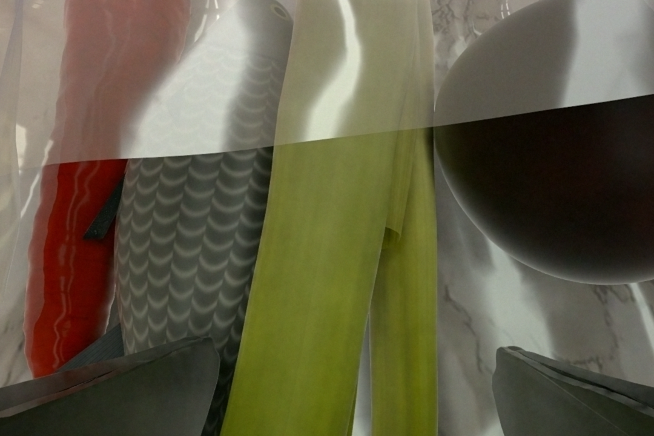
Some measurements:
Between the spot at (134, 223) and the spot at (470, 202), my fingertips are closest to the spot at (470, 202).
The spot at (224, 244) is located 47 mm from the end effector's fingertips.
